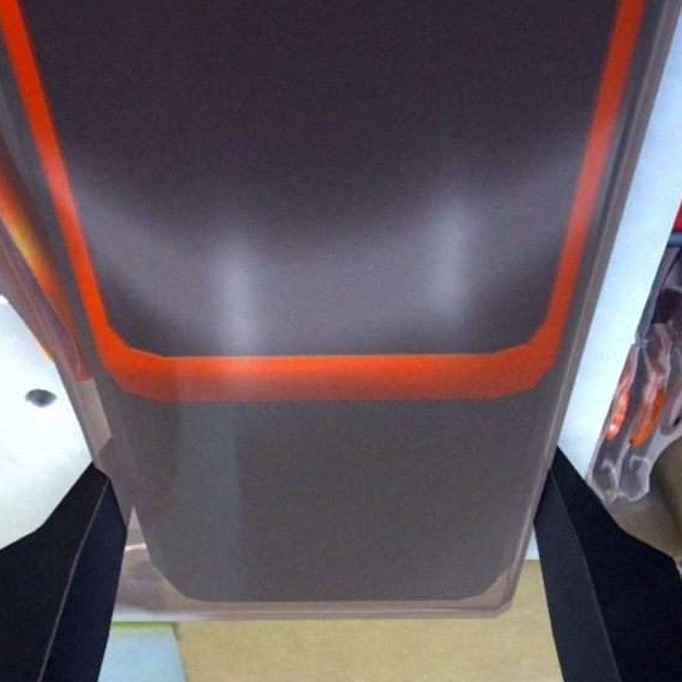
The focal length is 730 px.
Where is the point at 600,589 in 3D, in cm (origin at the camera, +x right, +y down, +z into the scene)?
(3.3, 3.2, 9.4)

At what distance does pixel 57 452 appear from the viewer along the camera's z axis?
13.7 centimetres

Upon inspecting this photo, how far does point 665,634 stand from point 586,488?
2.4cm

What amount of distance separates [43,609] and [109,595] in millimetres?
20

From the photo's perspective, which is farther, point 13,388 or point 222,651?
point 222,651

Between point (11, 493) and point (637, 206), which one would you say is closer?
point (637, 206)

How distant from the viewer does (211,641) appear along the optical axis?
22.82 inches

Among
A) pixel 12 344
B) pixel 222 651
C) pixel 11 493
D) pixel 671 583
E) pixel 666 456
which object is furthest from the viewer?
pixel 222 651

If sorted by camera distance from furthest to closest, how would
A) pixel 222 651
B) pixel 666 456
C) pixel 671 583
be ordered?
pixel 222 651, pixel 666 456, pixel 671 583

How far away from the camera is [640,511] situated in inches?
21.50

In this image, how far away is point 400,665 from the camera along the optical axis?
591mm

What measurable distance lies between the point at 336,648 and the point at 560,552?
1.710 ft

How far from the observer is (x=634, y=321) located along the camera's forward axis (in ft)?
0.386

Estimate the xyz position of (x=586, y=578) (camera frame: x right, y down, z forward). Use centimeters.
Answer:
(3.2, 3.1, 9.6)

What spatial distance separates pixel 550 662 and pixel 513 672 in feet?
0.105

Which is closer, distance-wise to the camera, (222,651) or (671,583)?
(671,583)

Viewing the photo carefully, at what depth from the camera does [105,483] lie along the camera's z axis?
0.109m

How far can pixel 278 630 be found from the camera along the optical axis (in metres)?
0.571

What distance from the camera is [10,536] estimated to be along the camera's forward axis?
0.509 ft

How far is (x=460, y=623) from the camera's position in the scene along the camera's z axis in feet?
1.841

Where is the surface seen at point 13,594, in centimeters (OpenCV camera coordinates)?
(-4.2, 3.2, 9.2)

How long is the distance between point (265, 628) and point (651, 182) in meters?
0.539
